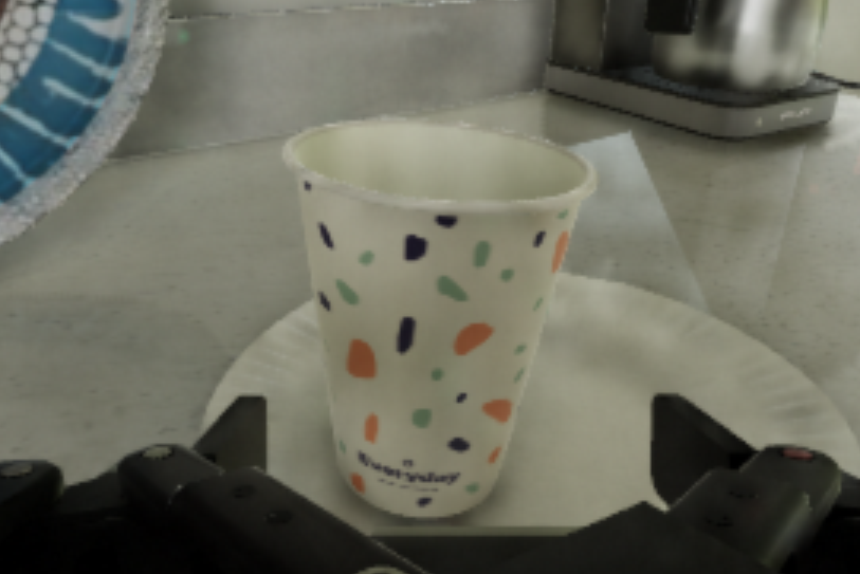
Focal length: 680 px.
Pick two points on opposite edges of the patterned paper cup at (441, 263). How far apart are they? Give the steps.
True span ~ 13.2 cm
Edge pixels: (441, 120), (441, 516)
Span in the image = 516 - 120 = 396 px
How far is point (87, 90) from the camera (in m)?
0.42
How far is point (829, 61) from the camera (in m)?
1.18
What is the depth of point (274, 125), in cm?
62.7
